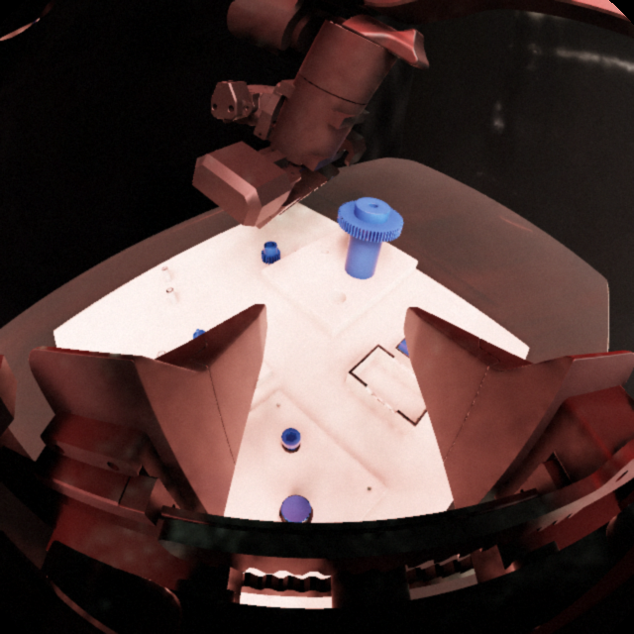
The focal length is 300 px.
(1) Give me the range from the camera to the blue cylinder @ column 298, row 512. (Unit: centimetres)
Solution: 13.0
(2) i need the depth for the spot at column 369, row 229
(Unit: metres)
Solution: 0.246
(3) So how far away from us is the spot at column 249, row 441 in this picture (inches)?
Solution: 7.6
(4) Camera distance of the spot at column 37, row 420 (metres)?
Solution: 0.184
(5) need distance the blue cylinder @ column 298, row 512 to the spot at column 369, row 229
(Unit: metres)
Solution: 0.218
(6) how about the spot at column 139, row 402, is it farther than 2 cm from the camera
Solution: Yep
